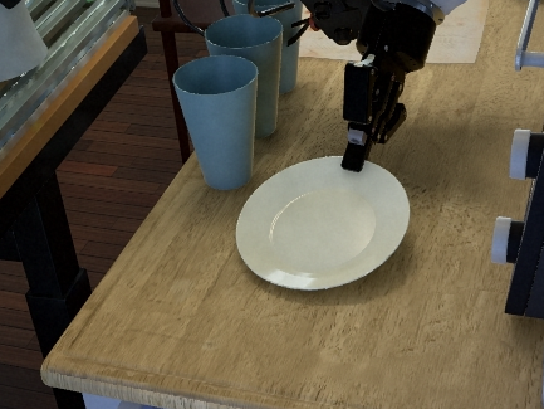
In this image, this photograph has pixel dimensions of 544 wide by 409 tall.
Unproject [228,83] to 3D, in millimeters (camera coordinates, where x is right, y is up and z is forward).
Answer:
(-47, 130, 1064)

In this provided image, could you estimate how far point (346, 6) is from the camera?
1.048m

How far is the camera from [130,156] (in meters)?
2.881

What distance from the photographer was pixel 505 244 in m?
0.817

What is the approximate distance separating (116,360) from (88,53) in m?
0.711

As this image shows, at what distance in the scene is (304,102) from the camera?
121.2 centimetres

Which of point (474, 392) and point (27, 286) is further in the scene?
point (27, 286)

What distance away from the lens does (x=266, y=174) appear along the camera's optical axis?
1088 millimetres

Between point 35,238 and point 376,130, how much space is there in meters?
0.638

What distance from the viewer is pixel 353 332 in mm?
868

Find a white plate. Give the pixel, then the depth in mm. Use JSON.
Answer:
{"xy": [292, 220], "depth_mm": 984}

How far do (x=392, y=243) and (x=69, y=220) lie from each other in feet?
6.031

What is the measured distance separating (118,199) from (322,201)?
1773mm

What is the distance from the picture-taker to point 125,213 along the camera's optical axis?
2646 mm

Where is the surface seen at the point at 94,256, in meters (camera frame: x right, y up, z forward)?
(-0.448, -0.130, 2.501)

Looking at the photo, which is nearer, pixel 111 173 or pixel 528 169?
pixel 528 169

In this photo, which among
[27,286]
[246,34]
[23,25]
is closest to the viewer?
[246,34]

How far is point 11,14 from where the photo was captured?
1301 mm
